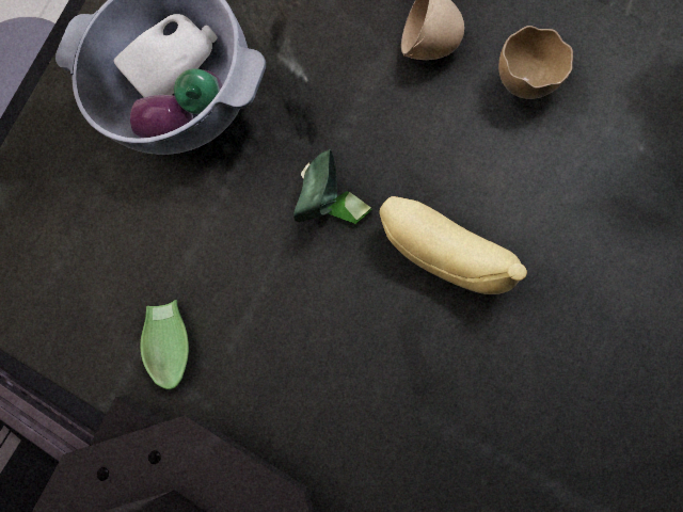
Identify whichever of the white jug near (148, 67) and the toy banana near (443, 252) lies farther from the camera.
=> the white jug
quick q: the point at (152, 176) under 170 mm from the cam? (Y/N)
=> N
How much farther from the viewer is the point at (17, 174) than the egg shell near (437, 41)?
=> 87 mm
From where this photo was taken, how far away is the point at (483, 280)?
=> 295 mm
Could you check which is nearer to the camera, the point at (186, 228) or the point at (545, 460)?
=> the point at (545, 460)
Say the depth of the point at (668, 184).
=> 319 mm
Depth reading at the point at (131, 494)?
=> 318 mm
